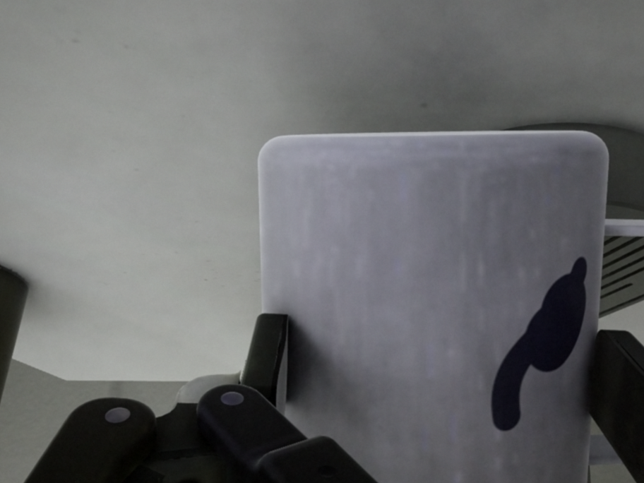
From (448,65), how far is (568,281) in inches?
3.29

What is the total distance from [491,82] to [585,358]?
91 millimetres

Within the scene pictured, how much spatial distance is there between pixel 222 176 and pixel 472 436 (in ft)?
0.529

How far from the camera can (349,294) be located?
142 millimetres

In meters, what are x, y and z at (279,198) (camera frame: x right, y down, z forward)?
(-0.010, -0.010, 0.153)

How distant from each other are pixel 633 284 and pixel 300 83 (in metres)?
0.153

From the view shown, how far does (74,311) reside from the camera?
447mm

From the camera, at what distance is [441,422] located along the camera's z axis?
14.1 centimetres

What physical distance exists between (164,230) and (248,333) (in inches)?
6.20

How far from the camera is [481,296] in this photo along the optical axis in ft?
0.447

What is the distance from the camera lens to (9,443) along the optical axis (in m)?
0.865

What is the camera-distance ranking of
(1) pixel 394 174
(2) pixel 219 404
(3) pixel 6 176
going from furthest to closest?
1. (3) pixel 6 176
2. (1) pixel 394 174
3. (2) pixel 219 404

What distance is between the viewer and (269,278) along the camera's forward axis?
0.536 feet

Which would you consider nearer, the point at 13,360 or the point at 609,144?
the point at 609,144

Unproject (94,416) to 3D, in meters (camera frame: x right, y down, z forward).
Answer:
(-0.037, 0.029, 0.108)

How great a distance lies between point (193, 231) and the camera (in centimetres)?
31.9

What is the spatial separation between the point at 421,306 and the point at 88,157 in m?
0.176

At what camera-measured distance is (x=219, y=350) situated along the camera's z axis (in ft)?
1.655

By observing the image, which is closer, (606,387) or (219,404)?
(219,404)

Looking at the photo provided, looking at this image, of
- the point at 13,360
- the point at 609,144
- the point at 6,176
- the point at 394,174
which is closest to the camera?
the point at 394,174

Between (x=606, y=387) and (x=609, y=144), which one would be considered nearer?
(x=606, y=387)

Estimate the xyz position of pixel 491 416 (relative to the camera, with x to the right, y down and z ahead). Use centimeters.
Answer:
(3.6, 3.7, 14.1)

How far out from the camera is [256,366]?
0.432 feet
